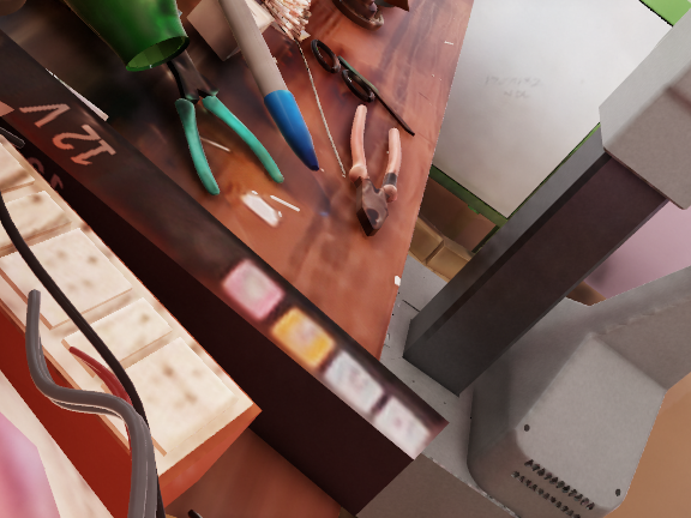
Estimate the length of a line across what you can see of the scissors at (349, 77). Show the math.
Physical size ~ 13.2 cm
Edge pixels: (310, 44), (411, 129)
Size in pixels = sqrt((411 - 310)**2 + (129 - 44)**2) = 132 px
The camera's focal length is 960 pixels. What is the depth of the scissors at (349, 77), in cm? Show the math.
Distance from the camera = focal length * physical size / size in pixels = 960 * 13.2 / 132 = 96.0 cm
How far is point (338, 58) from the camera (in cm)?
98.4
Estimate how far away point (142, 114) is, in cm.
70.7
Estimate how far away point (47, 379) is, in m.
0.305
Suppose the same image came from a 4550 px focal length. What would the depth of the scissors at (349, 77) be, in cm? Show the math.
Distance from the camera = focal length * physical size / size in pixels = 4550 * 13.2 / 132 = 455.0 cm
